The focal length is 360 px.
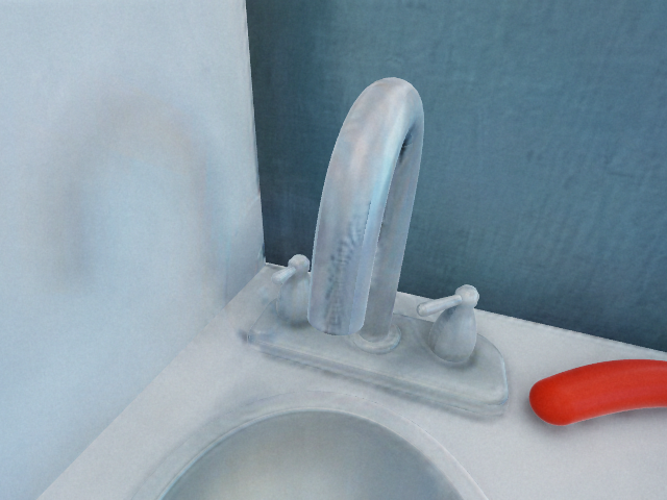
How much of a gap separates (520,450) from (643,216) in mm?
167

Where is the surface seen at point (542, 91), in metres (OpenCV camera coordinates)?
(0.124, -0.095, 0.212)

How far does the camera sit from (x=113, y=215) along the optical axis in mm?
154

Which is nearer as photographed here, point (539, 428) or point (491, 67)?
point (539, 428)

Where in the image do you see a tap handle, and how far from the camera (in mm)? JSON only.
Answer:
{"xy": [447, 329], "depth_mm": 202}

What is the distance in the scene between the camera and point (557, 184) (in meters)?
0.234

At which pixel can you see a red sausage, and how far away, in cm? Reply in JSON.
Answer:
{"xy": [657, 383], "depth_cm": 18.3}

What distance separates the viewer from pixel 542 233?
252 mm

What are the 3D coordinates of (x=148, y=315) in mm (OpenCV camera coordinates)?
(-97, 34, 186)

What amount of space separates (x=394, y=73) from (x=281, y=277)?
0.152m

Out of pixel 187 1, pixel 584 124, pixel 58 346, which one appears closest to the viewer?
pixel 58 346

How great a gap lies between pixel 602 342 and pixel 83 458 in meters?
0.306

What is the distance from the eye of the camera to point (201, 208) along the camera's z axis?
208 millimetres

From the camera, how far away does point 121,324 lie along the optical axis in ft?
0.560

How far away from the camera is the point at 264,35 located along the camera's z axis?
25.0 cm

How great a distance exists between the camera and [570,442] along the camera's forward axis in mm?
179

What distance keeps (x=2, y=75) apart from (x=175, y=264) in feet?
0.358

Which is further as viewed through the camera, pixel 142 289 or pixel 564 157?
pixel 564 157

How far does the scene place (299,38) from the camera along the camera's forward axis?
0.796 ft
